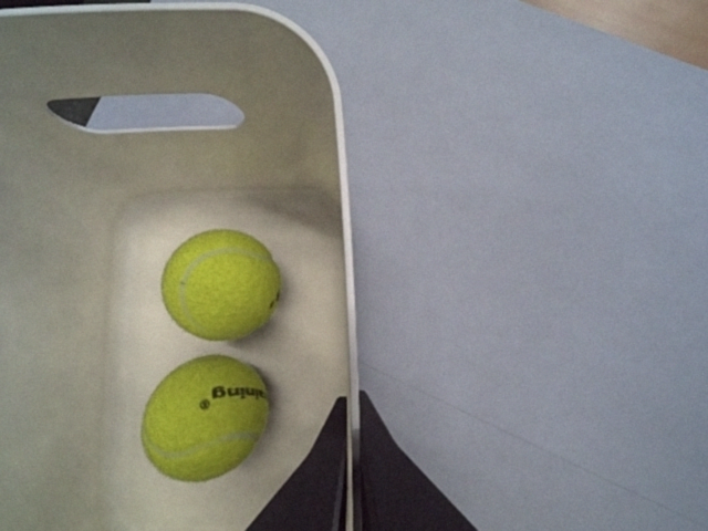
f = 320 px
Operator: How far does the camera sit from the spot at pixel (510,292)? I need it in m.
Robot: 0.226
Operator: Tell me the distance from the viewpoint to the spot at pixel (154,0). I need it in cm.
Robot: 25.5
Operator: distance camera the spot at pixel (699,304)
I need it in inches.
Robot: 8.7
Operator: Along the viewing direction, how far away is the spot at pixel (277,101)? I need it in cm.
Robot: 12.9
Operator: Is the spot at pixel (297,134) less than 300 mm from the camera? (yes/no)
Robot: yes
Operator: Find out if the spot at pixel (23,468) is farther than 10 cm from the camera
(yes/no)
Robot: yes
